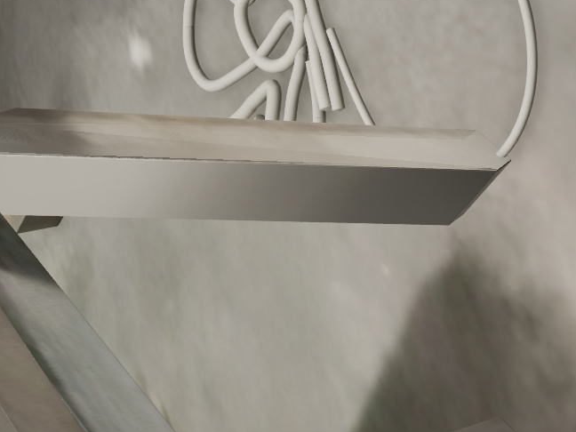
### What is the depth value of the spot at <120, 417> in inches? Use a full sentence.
Along the camera's viewing axis, the spot at <120, 417> is 25.7 inches out.

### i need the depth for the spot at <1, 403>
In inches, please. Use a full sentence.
From the viewpoint of this photo, the spot at <1, 403> is 23.5 inches away.

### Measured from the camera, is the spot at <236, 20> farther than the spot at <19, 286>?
yes

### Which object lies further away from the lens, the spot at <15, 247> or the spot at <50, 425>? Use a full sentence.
Between the spot at <50, 425> and the spot at <15, 247>, the one that lies farther from the camera is the spot at <15, 247>.

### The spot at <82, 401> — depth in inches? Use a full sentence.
The camera is separated from the spot at <82, 401> by 25.7 inches.

